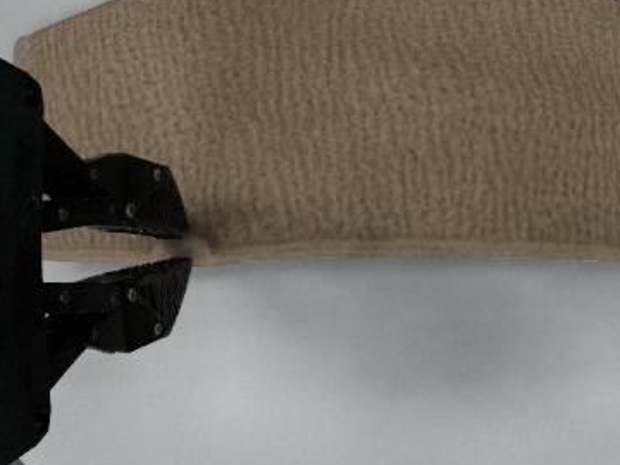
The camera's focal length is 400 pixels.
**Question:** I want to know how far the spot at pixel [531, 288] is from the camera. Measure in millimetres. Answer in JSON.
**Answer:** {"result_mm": 220}

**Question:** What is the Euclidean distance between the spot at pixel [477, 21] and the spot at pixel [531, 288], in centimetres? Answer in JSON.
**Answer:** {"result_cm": 15.7}

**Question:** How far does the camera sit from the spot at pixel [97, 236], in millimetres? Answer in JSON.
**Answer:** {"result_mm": 220}

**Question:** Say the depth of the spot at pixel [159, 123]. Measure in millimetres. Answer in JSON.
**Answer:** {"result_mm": 208}

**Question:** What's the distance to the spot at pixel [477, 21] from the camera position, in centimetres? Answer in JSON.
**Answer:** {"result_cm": 18.1}

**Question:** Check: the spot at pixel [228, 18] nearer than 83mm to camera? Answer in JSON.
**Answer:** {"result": false}

